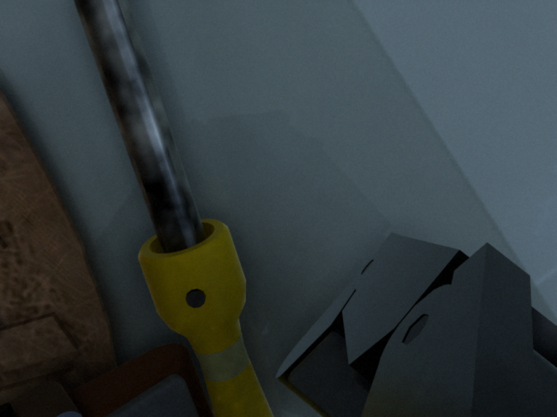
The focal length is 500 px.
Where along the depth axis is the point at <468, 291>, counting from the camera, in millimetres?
56 mm
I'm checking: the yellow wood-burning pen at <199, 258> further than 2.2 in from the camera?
yes
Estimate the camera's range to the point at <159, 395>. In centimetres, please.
12.5 cm
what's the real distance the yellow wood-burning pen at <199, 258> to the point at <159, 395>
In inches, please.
1.6 in
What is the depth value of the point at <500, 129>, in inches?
6.0 in
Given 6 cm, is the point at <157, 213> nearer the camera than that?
no
